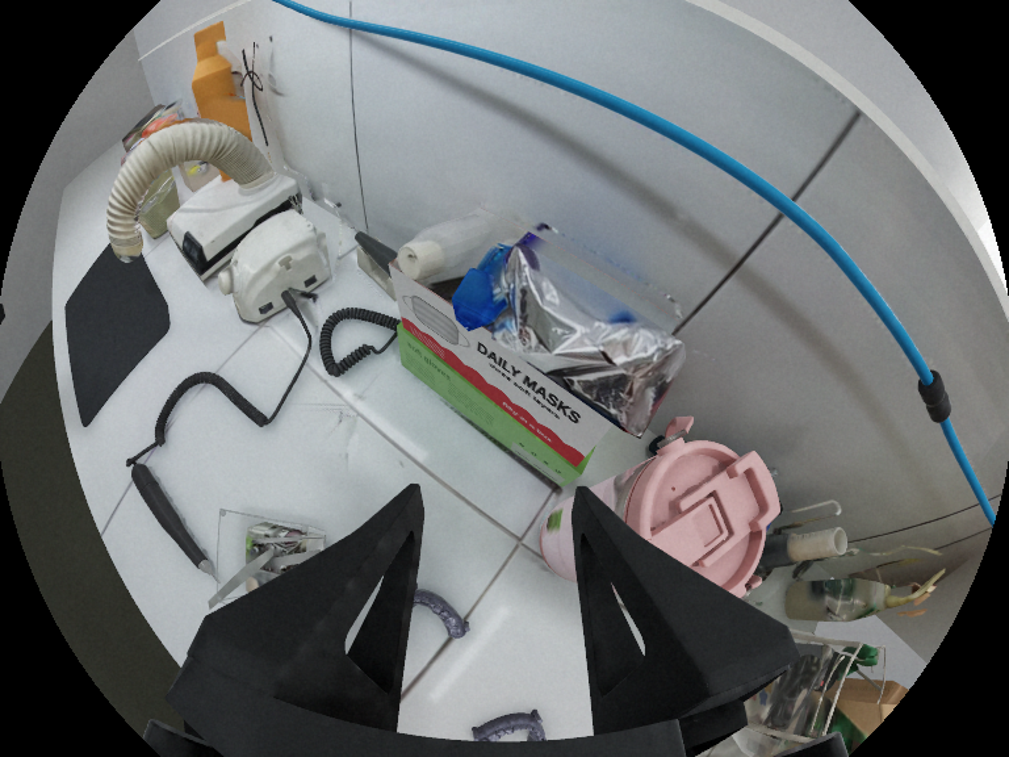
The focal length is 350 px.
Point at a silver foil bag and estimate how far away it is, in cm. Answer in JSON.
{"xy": [561, 317], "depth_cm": 19.4}
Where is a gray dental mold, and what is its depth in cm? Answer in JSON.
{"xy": [459, 631], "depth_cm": 25.7}
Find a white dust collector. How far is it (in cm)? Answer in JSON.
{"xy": [205, 230], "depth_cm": 36.2}
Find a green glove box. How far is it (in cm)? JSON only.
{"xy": [435, 377], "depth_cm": 35.2}
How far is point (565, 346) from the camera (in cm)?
19.7
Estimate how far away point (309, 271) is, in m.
0.38
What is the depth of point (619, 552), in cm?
6.4
